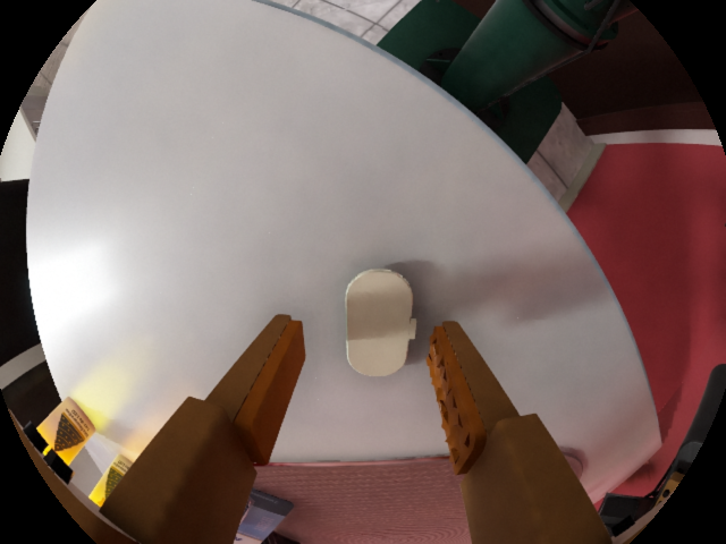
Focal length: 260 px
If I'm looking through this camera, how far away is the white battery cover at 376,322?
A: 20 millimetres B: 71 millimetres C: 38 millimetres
B

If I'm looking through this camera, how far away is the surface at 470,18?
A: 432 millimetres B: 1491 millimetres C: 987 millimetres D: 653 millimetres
A

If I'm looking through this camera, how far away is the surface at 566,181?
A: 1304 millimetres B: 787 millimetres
B

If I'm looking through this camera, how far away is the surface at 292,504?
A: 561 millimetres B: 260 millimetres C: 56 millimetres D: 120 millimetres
D

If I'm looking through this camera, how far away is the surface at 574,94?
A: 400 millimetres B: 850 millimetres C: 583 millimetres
C

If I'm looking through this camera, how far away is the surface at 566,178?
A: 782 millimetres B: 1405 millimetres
A

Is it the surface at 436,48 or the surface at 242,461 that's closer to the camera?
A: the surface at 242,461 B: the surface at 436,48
A

